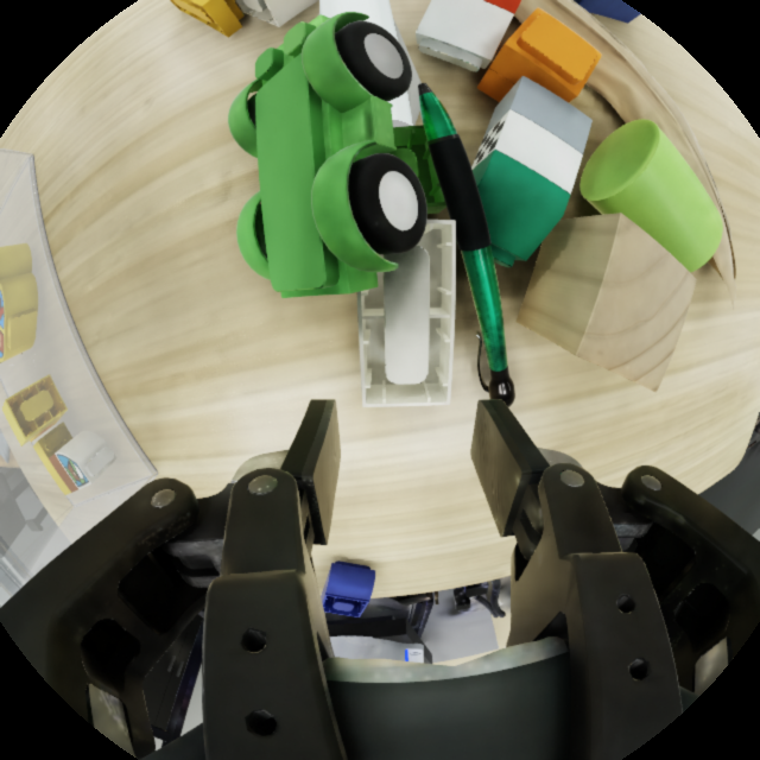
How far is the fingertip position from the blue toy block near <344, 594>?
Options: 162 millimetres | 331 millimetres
162 millimetres
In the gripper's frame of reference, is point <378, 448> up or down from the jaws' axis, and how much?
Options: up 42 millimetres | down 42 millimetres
down 42 millimetres
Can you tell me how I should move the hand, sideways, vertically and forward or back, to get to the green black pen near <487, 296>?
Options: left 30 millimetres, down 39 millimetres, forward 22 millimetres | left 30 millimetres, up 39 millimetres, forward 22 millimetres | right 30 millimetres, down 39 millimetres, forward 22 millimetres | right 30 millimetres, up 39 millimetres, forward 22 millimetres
right 30 millimetres, up 39 millimetres, forward 22 millimetres
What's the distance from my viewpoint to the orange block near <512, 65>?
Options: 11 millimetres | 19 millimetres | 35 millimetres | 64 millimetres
64 millimetres
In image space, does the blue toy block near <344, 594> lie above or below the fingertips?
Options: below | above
below
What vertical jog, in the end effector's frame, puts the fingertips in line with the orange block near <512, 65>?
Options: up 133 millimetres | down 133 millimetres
up 133 millimetres
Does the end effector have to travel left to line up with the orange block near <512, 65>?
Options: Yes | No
No
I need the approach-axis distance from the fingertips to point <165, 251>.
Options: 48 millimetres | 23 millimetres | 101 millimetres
48 millimetres
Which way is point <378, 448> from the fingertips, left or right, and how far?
left 9 millimetres
